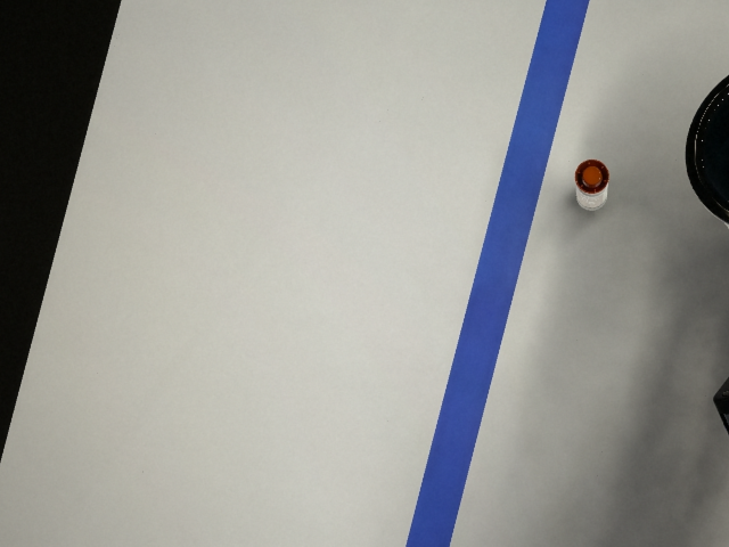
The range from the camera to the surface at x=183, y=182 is 1.71 metres.
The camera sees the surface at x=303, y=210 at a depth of 1.71 metres.
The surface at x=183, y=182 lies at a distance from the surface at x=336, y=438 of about 0.17 metres.
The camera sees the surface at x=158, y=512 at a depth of 1.70 metres.
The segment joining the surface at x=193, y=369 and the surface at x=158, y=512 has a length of 0.08 metres.
